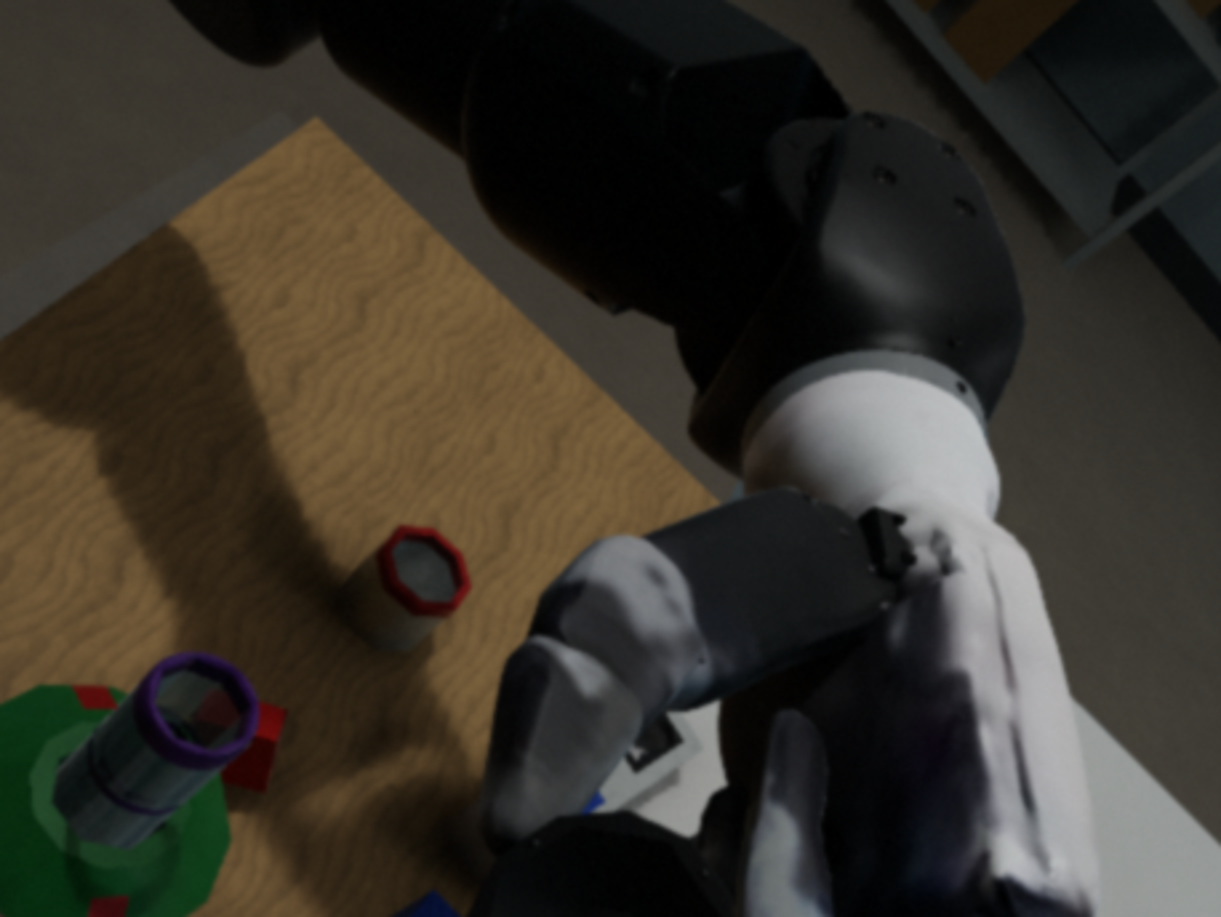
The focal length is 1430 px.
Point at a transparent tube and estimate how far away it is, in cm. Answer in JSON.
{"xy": [107, 777], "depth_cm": 28.8}
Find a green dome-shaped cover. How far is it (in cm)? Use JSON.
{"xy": [17, 830], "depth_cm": 29.7}
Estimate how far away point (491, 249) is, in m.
1.959
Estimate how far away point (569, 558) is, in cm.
64.9
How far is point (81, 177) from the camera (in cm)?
154.2
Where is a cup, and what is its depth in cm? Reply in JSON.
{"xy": [395, 585], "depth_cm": 52.7}
